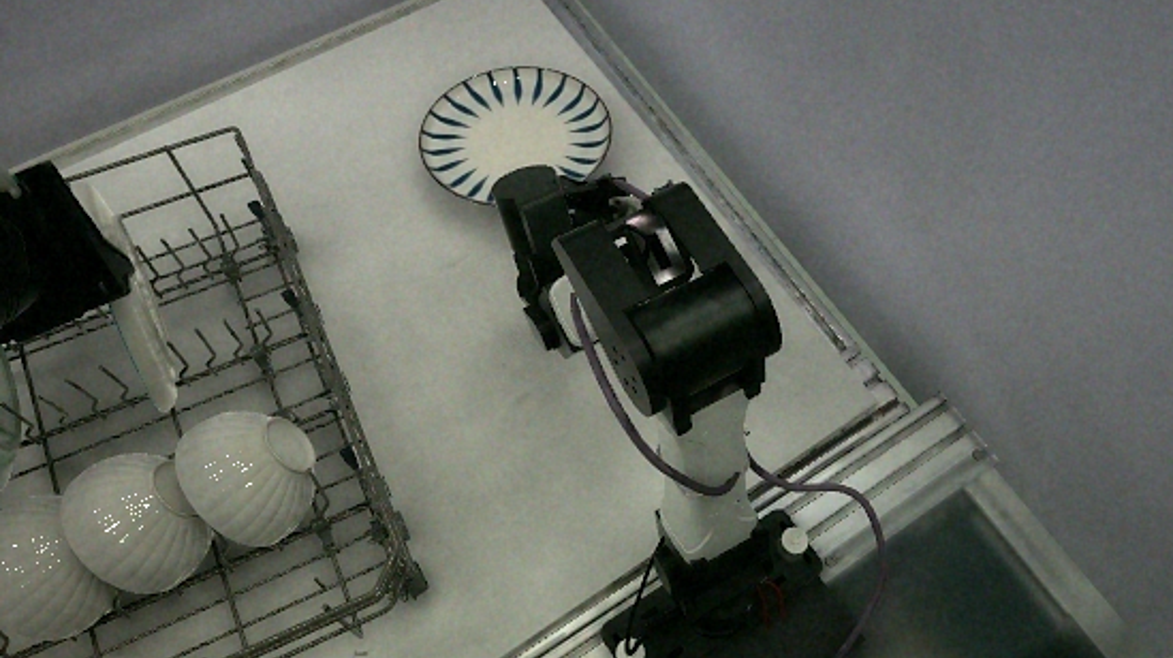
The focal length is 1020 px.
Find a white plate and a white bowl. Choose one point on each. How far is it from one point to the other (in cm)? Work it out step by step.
White plate: at (515, 99), depth ≈ 112.6 cm
White bowl: at (268, 498), depth ≈ 82.6 cm
Gap in the image plane ≈ 41.9 cm
Depth gap = 112.6 − 82.6 = 30.0 cm
Total distance = √(gap in the image plane² + depth gap²) = √(41.9² + 30.0²) = 51.5 cm
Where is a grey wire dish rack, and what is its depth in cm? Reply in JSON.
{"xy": [278, 238], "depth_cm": 88.3}
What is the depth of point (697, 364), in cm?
58.7
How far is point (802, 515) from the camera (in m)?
0.963
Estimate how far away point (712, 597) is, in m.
0.831
